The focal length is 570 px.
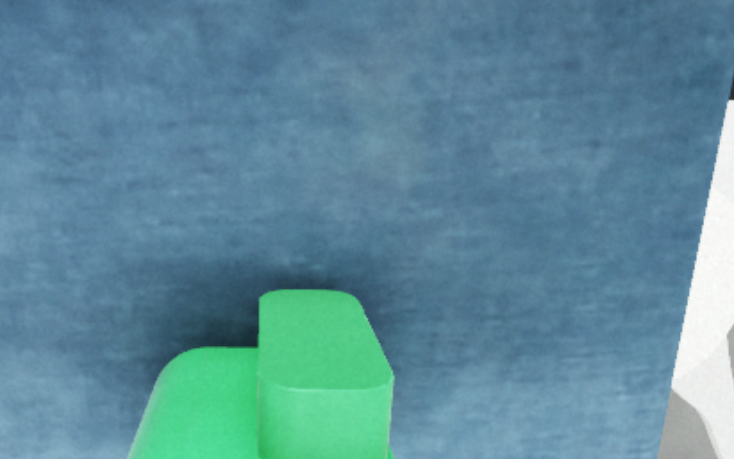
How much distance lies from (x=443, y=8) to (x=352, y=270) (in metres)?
0.07

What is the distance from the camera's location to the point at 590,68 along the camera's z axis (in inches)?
6.49

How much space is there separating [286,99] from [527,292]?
8.9cm

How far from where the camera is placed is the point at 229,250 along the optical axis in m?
0.16

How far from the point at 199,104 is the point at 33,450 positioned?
4.76 inches

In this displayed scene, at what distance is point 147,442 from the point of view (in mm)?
118

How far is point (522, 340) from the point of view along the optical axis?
0.18 meters

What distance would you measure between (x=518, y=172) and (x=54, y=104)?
0.13 m

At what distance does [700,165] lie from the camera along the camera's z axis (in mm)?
177

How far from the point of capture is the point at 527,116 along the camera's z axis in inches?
6.48

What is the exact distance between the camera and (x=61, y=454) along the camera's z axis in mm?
162

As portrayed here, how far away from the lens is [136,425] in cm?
16.4

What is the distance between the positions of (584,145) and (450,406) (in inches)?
3.31

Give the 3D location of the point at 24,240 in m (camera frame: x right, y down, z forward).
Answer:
(-0.098, 0.003, 0.146)

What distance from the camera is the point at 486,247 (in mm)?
171

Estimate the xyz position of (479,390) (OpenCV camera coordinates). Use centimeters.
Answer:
(3.3, 5.0, 18.1)

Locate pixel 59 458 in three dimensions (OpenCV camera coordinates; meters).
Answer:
(-0.098, 0.073, 0.162)
